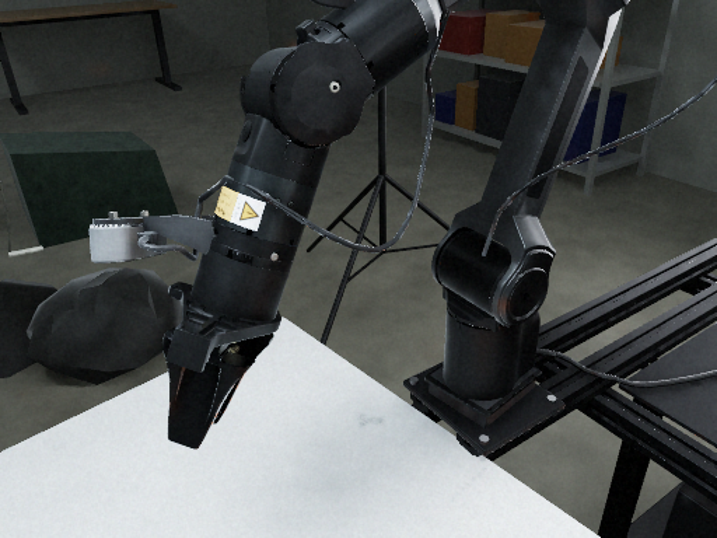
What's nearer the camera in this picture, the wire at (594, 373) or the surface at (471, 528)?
The surface at (471, 528)
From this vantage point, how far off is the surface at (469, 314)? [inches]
20.9 in
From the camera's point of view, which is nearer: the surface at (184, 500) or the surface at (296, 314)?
The surface at (184, 500)
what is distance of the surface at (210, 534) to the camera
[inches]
19.5 in
